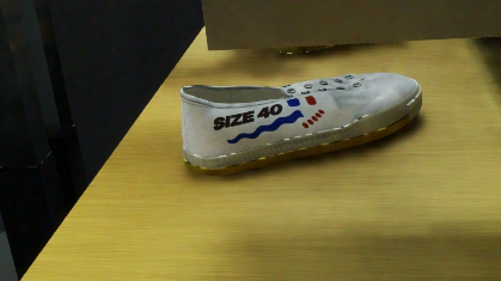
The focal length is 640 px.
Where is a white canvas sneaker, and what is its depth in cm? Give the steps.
Pixel: (222, 144)
Edge pixels: (182, 132), (415, 115)
Size in pixels = sqrt((415 - 182)**2 + (132 - 115)**2) = 234 px
True size ~ 22.8 cm
Depth = focal length * true size / size in pixels = 640 * 22.8 / 234 = 62.4 cm
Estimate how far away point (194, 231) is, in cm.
51.1
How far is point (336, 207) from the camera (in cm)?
52.5
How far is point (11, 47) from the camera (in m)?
0.90
